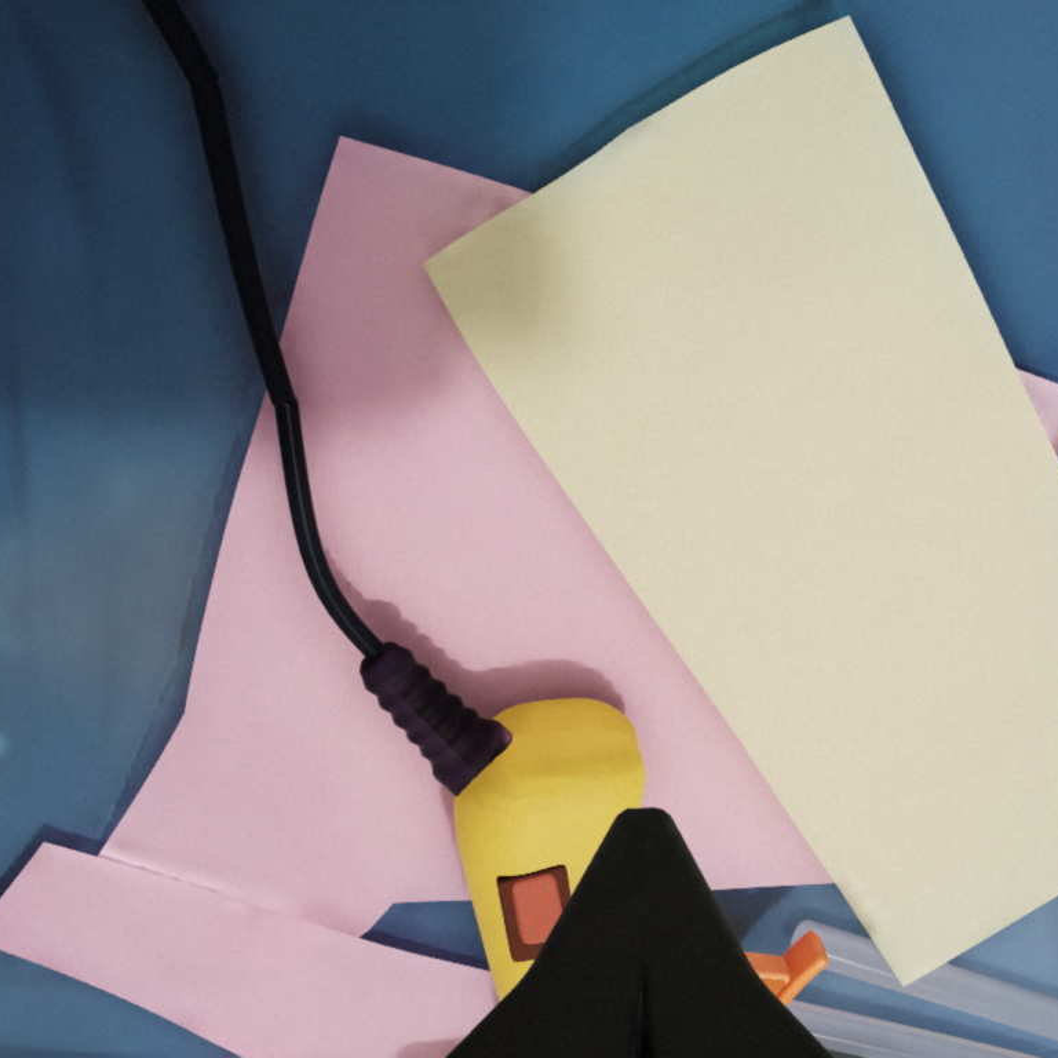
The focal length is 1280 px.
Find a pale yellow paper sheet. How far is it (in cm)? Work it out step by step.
Position in the image: (802, 339)
Endpoints: (655, 622), (1031, 402)
Apparent size = √((1031 − 655)² + (622 − 402)²) = 436 px
True size ≈ 6.2 cm
Distance from the camera = focal length × true size ÷ apparent size = 1280 × 6.2 ÷ 436 = 18.2 cm
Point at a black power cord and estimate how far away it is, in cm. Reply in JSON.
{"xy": [219, 146], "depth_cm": 15.5}
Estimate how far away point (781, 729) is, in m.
0.20
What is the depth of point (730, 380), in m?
0.17
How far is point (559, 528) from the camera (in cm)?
18.6
